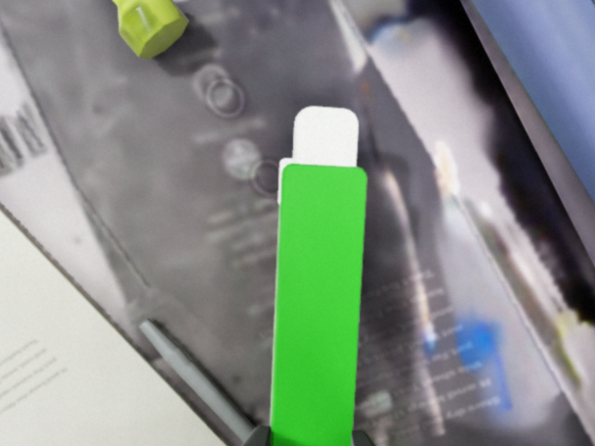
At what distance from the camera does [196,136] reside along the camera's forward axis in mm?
122

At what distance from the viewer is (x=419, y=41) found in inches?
4.83

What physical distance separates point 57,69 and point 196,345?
0.074 metres

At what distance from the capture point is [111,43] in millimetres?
118

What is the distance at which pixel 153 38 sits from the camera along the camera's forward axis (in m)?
0.106

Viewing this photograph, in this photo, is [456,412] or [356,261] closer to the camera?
[356,261]

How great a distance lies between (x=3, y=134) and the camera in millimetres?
119

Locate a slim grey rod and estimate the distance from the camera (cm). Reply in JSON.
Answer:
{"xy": [218, 398], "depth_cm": 12.7}

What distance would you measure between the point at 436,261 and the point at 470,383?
3.6 cm

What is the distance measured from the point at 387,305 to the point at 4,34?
11.2 centimetres

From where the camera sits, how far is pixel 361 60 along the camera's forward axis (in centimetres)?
12.2

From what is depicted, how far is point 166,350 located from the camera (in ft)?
0.407

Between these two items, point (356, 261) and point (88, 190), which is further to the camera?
point (88, 190)

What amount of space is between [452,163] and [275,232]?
0.048 m

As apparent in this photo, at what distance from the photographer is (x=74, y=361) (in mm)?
125

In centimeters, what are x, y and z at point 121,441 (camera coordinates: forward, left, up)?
(12.9, 4.5, -5.6)

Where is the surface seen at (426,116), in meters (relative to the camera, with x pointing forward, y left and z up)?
(0.125, -0.032, 0.027)
